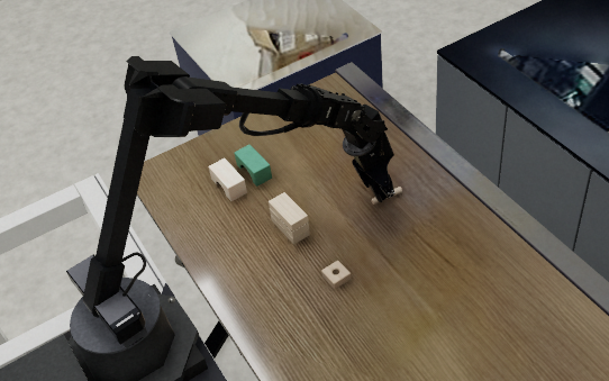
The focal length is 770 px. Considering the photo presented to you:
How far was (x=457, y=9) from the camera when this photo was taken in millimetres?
2718

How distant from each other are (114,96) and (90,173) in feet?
1.183

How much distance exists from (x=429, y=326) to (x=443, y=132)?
109.4 cm

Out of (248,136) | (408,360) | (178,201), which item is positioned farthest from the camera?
(248,136)

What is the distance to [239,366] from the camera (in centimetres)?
181.3

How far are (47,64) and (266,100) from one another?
2.097m

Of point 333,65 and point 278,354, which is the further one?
point 333,65

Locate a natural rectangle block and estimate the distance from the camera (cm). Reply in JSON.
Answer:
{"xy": [290, 211], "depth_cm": 105.5}

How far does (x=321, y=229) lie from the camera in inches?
42.64

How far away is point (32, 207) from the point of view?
3.808 ft

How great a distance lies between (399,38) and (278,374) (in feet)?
6.191

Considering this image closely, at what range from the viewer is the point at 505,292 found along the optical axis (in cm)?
97.9

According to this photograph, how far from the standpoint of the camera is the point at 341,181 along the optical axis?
3.753 ft

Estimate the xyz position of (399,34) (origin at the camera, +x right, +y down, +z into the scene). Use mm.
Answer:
(328, -540, 2650)

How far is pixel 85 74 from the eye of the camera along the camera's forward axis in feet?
8.746

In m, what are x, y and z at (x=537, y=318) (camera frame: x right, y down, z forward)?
(0.287, 0.158, 0.948)

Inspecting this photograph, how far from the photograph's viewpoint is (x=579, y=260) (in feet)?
3.268

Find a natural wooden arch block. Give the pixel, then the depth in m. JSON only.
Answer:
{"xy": [236, 188], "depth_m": 1.127}

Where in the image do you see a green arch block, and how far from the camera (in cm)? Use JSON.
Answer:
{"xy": [256, 165], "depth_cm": 114.4}

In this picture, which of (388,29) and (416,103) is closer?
(416,103)
